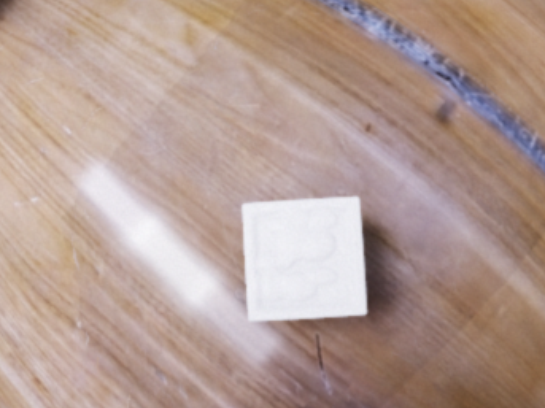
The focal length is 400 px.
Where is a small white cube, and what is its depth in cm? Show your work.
Location: (315, 278)
Opposite edges: (244, 262), (363, 255)
Apparent span = sqrt((363 - 244)**2 + (262 - 255)**2) = 119 px
Real span ~ 5.3 cm
Depth = focal length * real span / apparent span = 400 * 5.3 / 119 = 17.8 cm
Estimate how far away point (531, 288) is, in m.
0.231
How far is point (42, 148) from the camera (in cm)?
24.0
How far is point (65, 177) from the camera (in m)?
0.238
